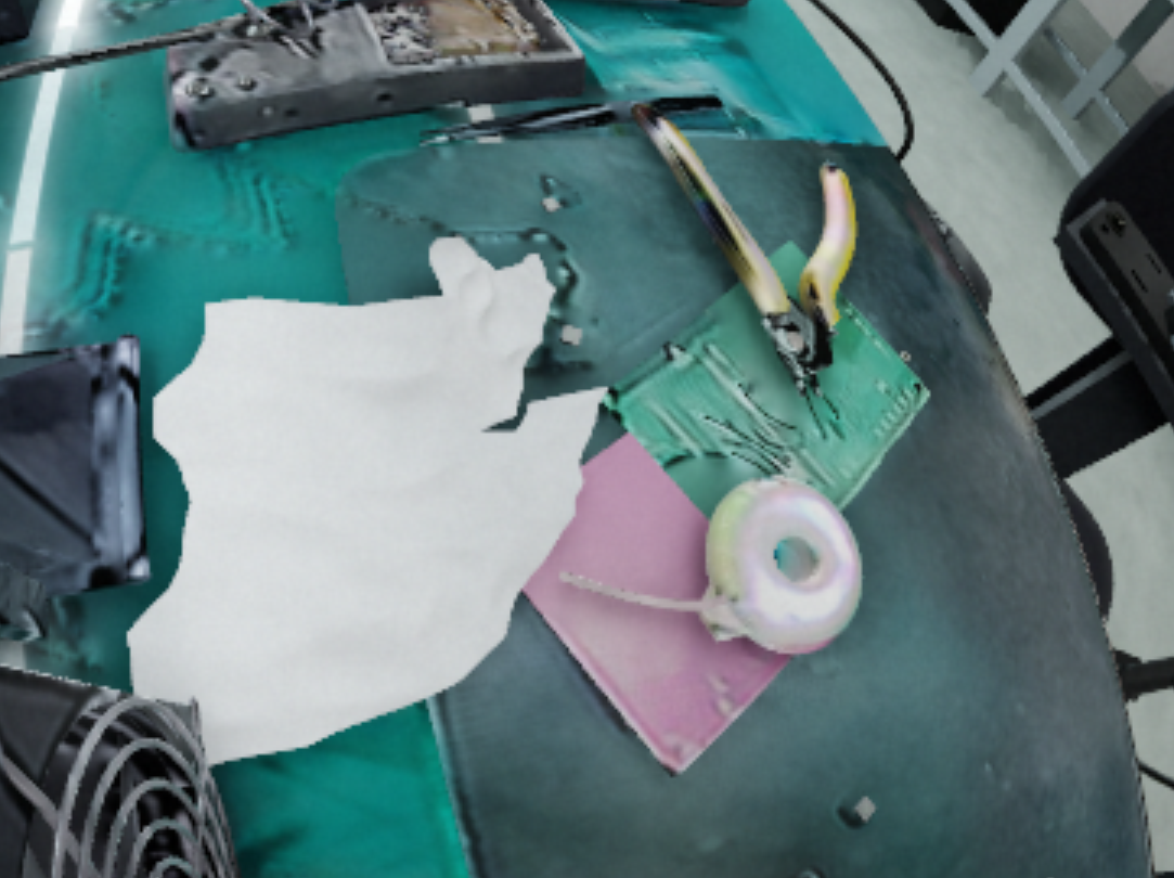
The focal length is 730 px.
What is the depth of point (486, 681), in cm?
17.4
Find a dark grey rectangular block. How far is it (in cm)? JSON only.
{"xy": [287, 53], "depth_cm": 23.5}
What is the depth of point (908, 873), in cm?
16.5
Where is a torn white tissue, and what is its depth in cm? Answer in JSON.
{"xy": [375, 586], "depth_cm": 16.8}
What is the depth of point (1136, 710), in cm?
111.0
